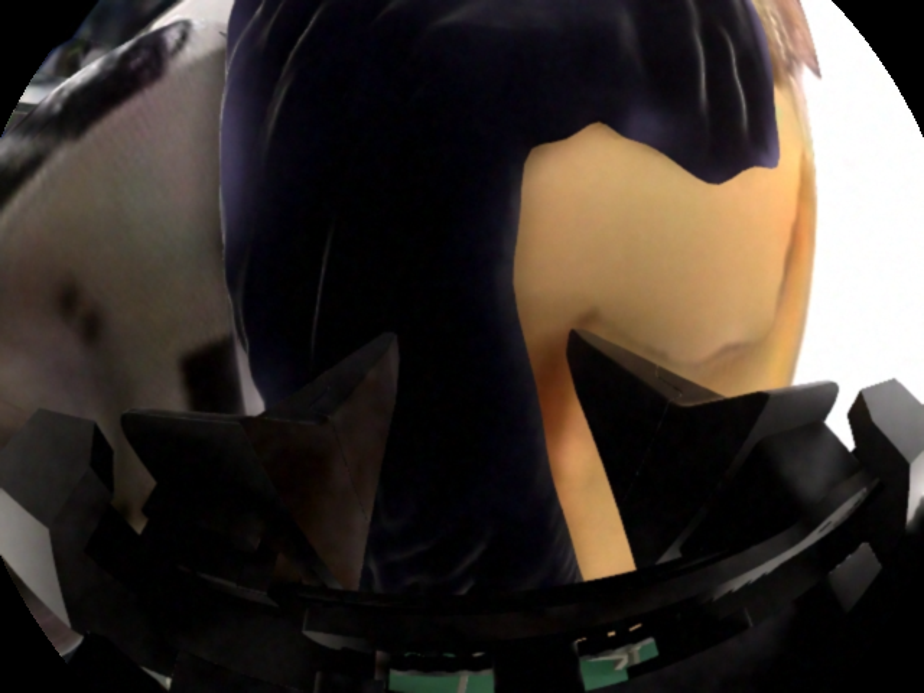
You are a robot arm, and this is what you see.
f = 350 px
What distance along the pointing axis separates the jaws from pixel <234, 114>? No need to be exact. About 5cm.
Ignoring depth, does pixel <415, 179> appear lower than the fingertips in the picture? No.
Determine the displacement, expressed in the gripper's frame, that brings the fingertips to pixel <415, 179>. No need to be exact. 2cm left; 5cm up; 3cm forward.
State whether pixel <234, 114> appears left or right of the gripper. Left.
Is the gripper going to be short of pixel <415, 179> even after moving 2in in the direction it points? No.
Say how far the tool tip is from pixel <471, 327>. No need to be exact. About 1cm.
